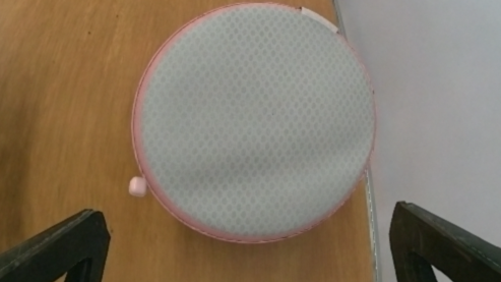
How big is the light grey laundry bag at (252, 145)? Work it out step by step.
True size ≈ 14.8 cm
Edges: (250, 243), (257, 2)
Apparent size = √((257 − 250)² + (243 − 2)²) = 241 px
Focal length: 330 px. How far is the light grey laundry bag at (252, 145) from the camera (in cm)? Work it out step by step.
Depth = focal length × true size / apparent size = 330 × 14.8 / 241 = 20.3 cm
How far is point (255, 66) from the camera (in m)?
0.192
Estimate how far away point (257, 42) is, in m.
0.194
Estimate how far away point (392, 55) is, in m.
0.444
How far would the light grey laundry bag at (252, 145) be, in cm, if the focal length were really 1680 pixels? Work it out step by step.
Depth = focal length × true size / apparent size = 1680 × 14.8 / 241 = 103.2 cm
